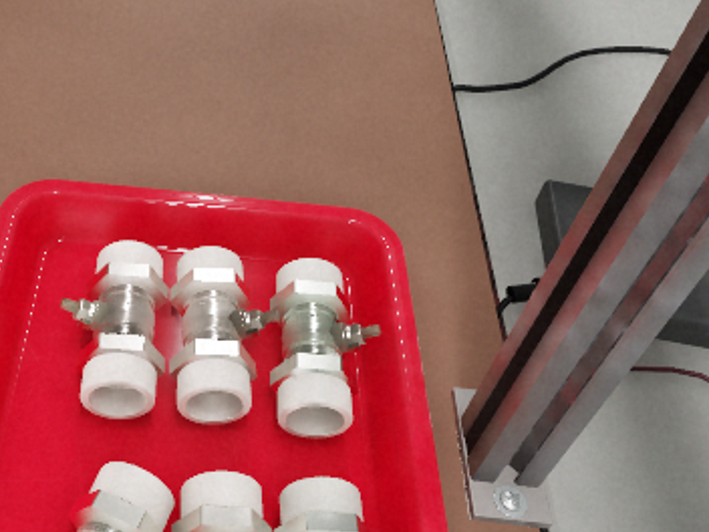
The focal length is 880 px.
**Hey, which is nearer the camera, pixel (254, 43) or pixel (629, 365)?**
Pixel (629, 365)

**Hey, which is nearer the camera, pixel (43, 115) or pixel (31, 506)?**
Pixel (31, 506)

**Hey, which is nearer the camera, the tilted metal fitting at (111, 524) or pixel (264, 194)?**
The tilted metal fitting at (111, 524)

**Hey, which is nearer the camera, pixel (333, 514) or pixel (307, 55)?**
Pixel (333, 514)

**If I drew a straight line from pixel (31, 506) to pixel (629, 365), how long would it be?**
Roughly 30.7 cm

